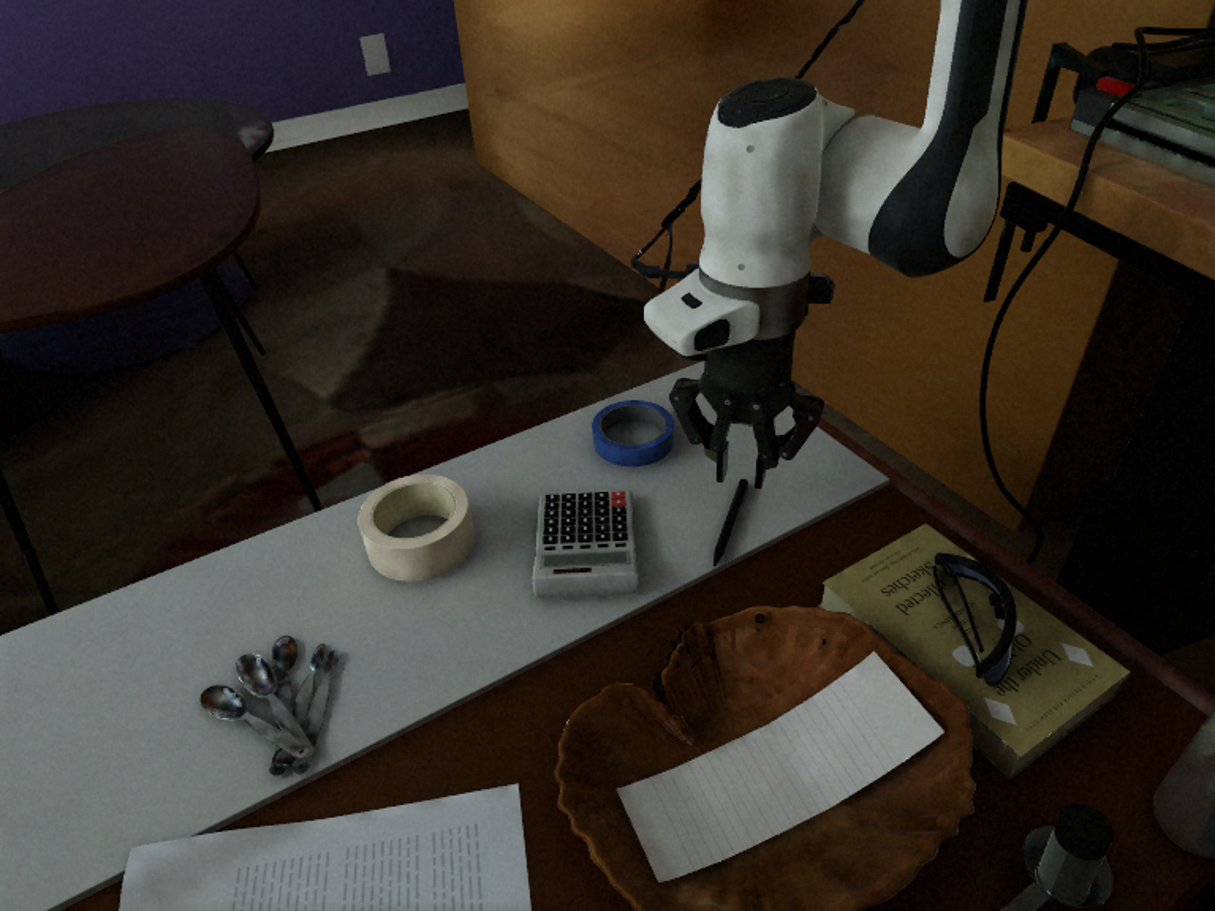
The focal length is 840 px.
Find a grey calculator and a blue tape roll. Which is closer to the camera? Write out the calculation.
Grey calculator: pixel (579, 554), depth: about 79.7 cm
Blue tape roll: pixel (601, 424), depth: about 95.3 cm
Comparison: 79.7 < 95.3
Closer: grey calculator
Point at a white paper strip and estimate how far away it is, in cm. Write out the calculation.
Position in the image: (823, 766)
Edges: (641, 842), (914, 696)
Size in pixels = sqrt((914 - 641)^2 + (842 - 696)^2) = 310 px
Physical size: about 23.5 cm
Distance from the camera = focal length * physical size / size in pixels = 840 * 23.5 / 310 = 63.7 cm
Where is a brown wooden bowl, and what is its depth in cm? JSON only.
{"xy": [731, 661], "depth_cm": 70.2}
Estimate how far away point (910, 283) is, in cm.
145.2
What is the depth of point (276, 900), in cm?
58.7
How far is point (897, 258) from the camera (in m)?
0.61
